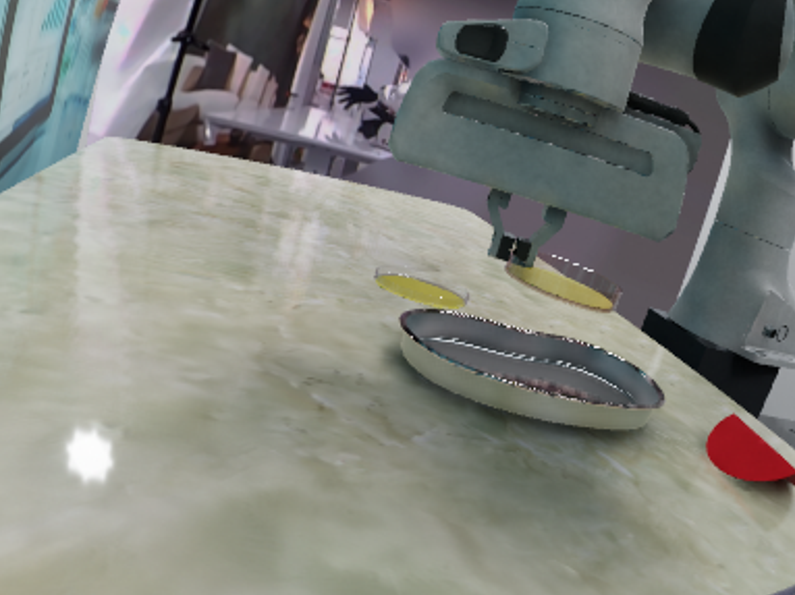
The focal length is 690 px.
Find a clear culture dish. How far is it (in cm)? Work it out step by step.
Position in the image: (565, 291)
Opposite edges: (508, 259), (618, 303)
Span in the image = √((618 - 508)² + (303 - 259)²) = 118 px
True span ≈ 8.0 cm
Distance = focal length · true span / span in the image = 690 · 8.0 / 118 = 46.8 cm
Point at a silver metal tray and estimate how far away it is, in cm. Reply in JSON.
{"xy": [580, 384], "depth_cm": 48.9}
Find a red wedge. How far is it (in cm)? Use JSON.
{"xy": [729, 450], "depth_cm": 42.0}
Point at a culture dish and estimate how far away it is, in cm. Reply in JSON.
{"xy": [436, 289], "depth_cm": 63.8}
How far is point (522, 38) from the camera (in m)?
0.39
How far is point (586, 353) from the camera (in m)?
0.52
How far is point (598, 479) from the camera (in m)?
0.36
